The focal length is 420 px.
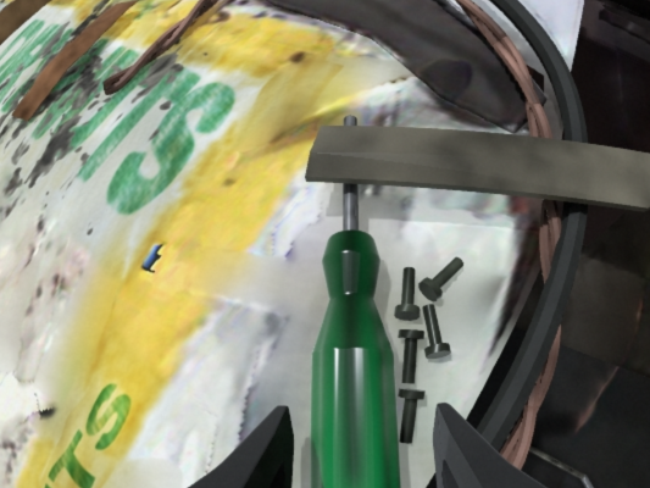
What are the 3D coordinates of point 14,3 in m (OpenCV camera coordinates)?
(-0.183, -0.140, 0.168)

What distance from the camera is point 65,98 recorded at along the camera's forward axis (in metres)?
0.19

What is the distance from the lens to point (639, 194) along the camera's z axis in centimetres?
11.6

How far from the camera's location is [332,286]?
119 millimetres

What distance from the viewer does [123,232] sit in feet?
0.49

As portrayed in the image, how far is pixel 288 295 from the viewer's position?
0.439 feet

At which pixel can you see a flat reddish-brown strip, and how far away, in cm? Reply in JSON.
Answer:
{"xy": [65, 54], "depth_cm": 19.2}

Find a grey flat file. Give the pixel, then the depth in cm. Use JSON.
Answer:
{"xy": [594, 179], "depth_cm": 11.9}

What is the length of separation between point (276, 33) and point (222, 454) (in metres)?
0.18

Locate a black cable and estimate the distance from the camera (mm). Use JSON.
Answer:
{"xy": [535, 333], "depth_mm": 113}

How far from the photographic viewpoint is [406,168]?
0.13 m

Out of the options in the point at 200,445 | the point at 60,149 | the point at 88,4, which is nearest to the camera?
the point at 200,445

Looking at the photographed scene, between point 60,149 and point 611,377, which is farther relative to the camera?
point 611,377

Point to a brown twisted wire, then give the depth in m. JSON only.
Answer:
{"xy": [534, 110], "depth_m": 0.140}

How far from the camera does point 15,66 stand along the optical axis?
215 mm

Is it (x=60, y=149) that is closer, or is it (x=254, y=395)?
(x=254, y=395)

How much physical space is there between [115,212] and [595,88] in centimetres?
35.5

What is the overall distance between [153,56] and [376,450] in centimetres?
20.3

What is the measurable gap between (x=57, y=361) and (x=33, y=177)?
94 mm

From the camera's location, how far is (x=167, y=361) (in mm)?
129

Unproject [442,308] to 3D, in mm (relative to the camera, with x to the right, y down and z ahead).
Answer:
(37, 20, 127)
